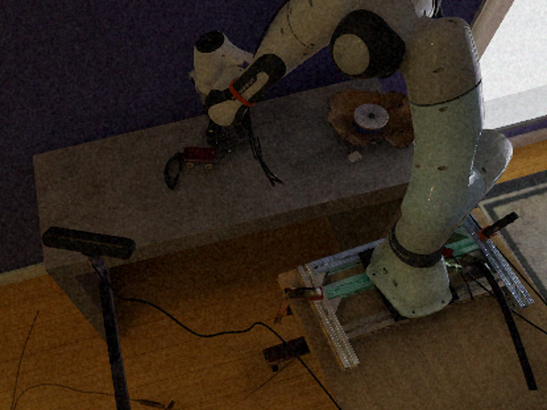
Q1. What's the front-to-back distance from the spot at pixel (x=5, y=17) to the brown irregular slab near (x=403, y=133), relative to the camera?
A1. about 44cm

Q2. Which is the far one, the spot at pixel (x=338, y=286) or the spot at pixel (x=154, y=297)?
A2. the spot at pixel (x=154, y=297)

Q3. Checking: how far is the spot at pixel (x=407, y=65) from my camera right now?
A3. about 86cm

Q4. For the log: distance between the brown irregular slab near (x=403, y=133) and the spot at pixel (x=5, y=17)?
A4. about 117cm

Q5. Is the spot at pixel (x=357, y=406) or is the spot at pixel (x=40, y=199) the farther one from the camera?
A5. the spot at pixel (x=40, y=199)

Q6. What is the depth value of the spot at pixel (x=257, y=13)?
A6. about 144cm

